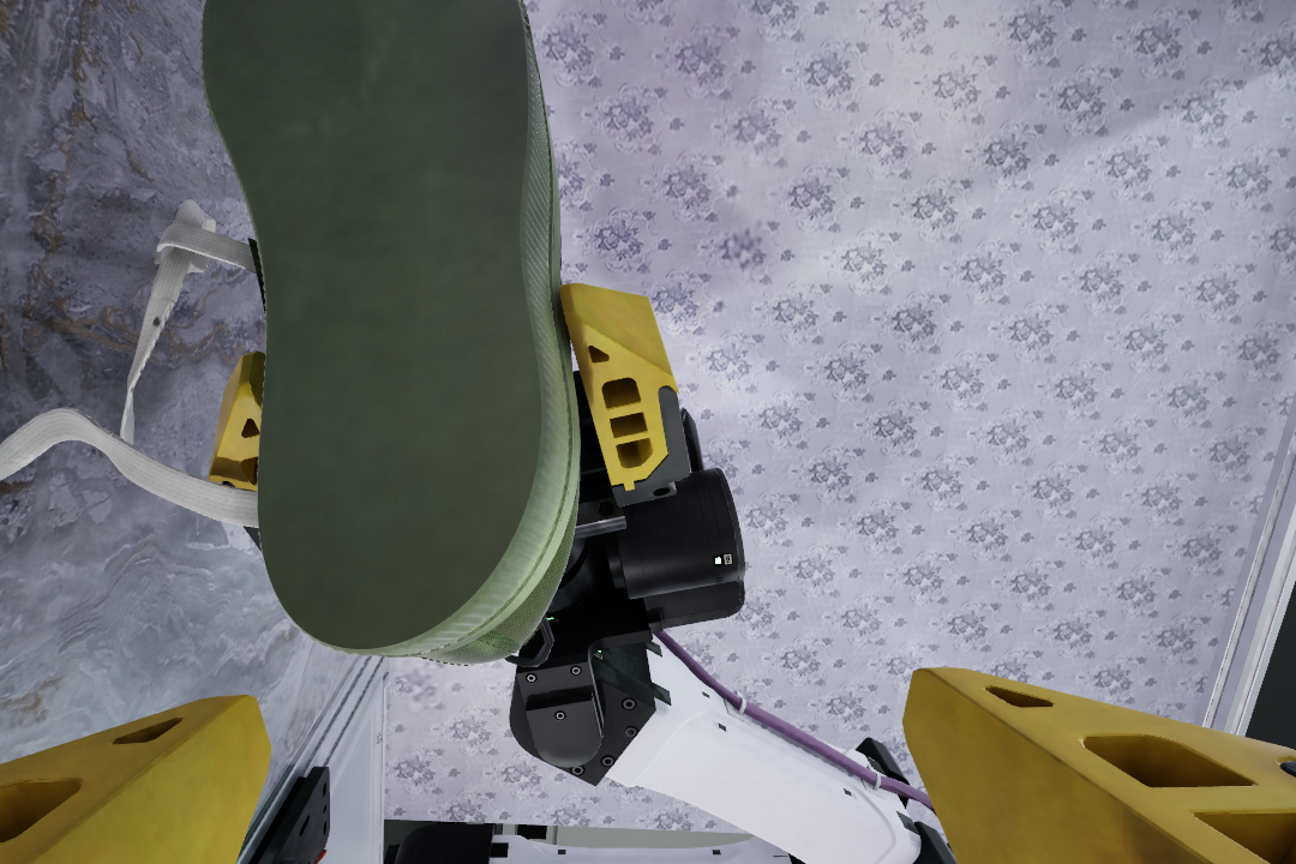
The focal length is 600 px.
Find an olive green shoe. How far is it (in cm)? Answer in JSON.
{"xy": [463, 424], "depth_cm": 13.1}
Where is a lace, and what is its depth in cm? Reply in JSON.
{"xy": [126, 462], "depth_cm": 16.5}
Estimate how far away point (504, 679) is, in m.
0.709
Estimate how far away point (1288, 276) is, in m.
0.642
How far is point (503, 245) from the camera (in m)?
0.145
